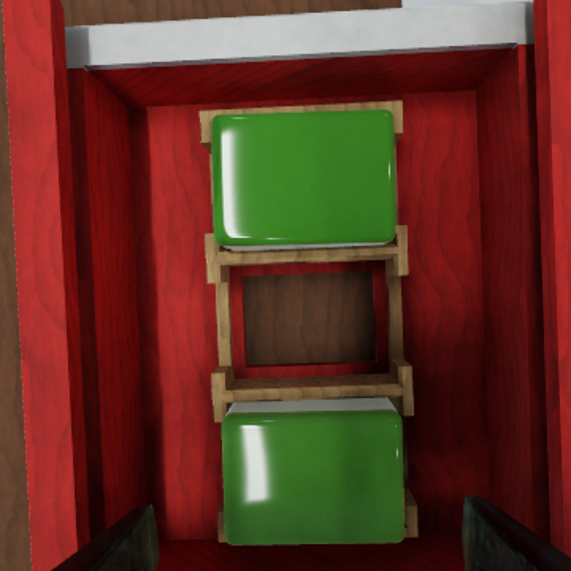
[INFO] L/R offset from the gripper to the green mahjong tile at 344,495: 0.4 inches to the right
[INFO] Euclidean distance to the point at 272,211 from fingertips: 3.1 inches
[INFO] closer object to fingertips the point at 310,148 vs the point at 482,156: The point at 310,148
[INFO] the green mahjong tile at 344,495 depth along approach from the gripper tips: 0.9 inches
